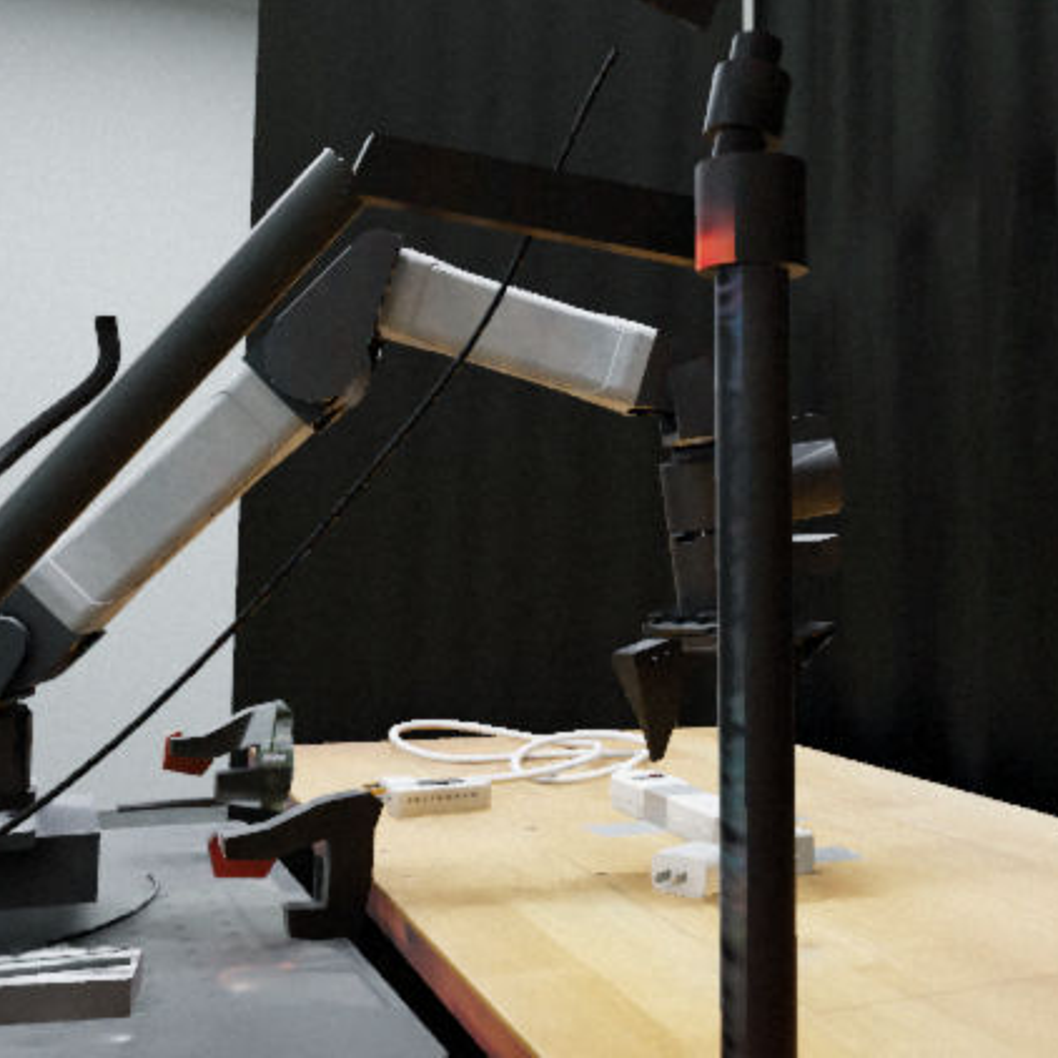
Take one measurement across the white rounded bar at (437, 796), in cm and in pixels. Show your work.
Actual size ≈ 8.9 cm
Endpoints: (386, 801), (491, 792)
Apparent size = √((491 - 386)² + (801 - 792)²) = 105 px
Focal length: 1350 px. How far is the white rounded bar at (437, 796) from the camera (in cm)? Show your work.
Depth = focal length · actual size / apparent size = 1350 · 8.9 / 105 = 114.4 cm
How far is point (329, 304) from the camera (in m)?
0.870
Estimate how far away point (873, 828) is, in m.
1.105
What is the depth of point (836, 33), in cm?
162.1
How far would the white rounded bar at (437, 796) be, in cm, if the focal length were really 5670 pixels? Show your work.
Depth = focal length · actual size / apparent size = 5670 · 8.9 / 105 = 480.6 cm
